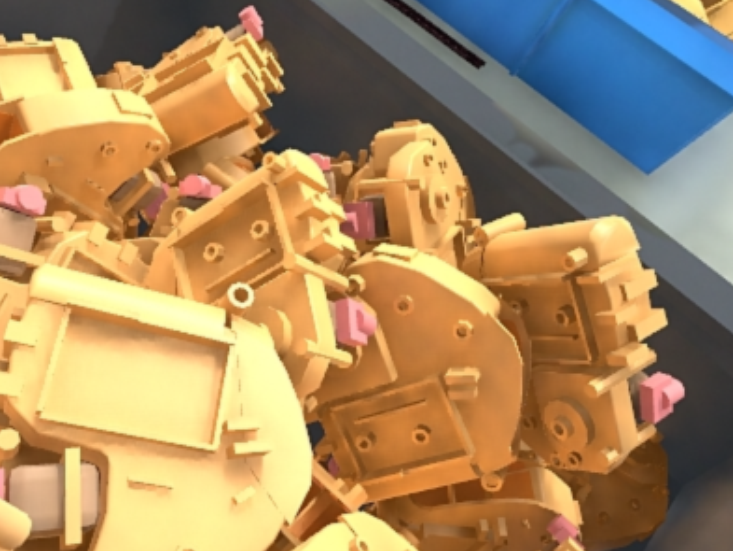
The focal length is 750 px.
Query: How do the surface at (34, 542) and the surface at (513, 479) compare, which is closer to the camera? Answer in a sentence.
Result: Of the two, the surface at (34, 542) and the surface at (513, 479), the one nearest the camera is the surface at (34, 542).
Query: From where this photo was taken, how far away is the surface at (137, 490)? Answer in a sentence.
Result: The distance between the lens and the surface at (137, 490) is 6.5 in.
Query: Depth reading at the gearbox near (159, 507)? Answer in a sentence.
Result: The gearbox near (159, 507) lies at roughly 6.5 in from the camera.
